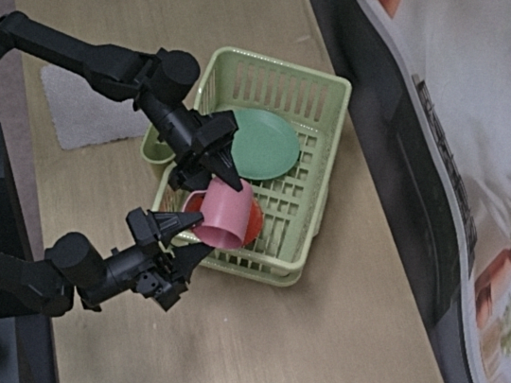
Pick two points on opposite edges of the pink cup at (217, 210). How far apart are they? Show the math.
True size ≈ 10.2 cm
Edges: (184, 204), (248, 217)
Size in the image = √((248 − 184)² + (217 − 204)²) = 65 px
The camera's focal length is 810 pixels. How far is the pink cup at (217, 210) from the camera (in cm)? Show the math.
Depth = focal length × true size / size in the image = 810 × 10.2 / 65 = 127.1 cm
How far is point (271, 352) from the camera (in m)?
1.492
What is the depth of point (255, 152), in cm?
164.0
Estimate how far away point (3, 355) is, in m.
1.416
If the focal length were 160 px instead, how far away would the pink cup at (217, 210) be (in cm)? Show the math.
Depth = focal length × true size / size in the image = 160 × 10.2 / 65 = 25.1 cm
